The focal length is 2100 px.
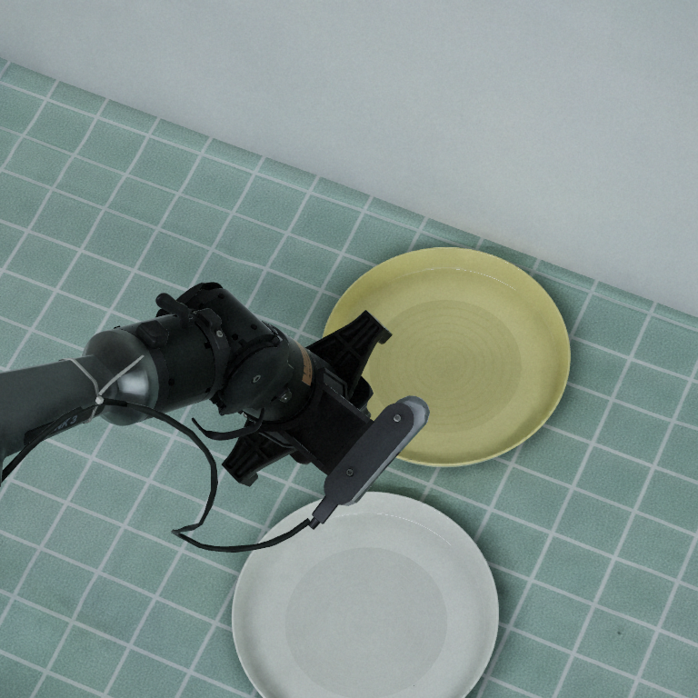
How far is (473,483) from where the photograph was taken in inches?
59.40

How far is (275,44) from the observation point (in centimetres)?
152.1

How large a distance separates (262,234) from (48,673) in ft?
1.258

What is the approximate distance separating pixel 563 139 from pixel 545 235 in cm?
12.8

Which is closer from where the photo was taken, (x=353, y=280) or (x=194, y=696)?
(x=194, y=696)

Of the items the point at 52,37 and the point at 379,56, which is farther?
the point at 52,37

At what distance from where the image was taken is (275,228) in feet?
5.336

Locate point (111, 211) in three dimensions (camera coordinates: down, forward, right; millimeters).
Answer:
(-108, 1641, -186)

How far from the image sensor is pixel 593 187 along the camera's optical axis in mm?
1488

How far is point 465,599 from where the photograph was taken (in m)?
1.461

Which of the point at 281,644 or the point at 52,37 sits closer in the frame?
the point at 281,644

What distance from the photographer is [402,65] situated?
57.90 inches

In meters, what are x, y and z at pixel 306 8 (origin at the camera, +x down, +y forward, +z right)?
(-0.238, 1.466, -0.030)

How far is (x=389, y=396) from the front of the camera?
1543 millimetres

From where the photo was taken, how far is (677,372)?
1.545 meters

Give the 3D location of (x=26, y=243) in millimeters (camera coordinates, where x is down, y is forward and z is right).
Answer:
(-82, 1633, -251)

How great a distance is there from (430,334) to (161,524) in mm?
247

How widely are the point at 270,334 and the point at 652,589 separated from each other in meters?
0.363

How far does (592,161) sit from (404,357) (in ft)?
0.693

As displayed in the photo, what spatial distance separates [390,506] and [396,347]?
0.134 metres

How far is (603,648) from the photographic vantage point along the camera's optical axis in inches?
56.76
